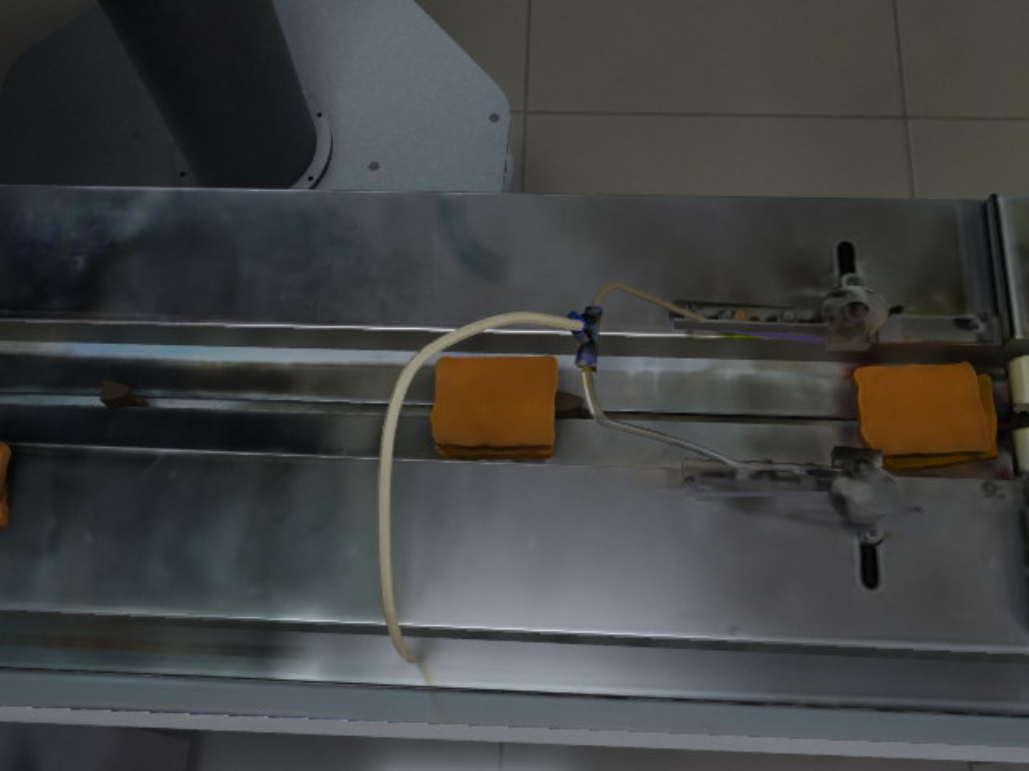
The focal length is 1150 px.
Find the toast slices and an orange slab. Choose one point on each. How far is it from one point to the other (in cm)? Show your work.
Toast slices: at (542, 453), depth: about 82.7 cm
Orange slab: at (939, 426), depth: about 81.0 cm
Difference across the image: about 28.1 cm
Depth difference = 82.7 - 81.0 = 1.7 cm
Total distance = sqrt(difference across the image^2 + depth difference^2) = sqrt(28.1^2 + 1.7^2) = 28.2 cm
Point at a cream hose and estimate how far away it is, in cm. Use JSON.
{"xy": [388, 587], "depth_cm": 64.7}
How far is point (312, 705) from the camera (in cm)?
78.5
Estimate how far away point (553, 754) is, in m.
1.502
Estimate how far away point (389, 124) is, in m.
1.406
